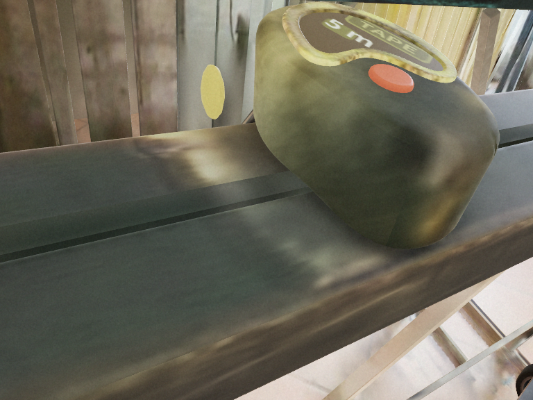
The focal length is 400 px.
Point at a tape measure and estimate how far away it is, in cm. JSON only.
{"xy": [408, 134], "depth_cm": 7.8}
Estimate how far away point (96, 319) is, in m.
0.071
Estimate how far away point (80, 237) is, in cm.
8.2
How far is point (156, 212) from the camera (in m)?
0.091
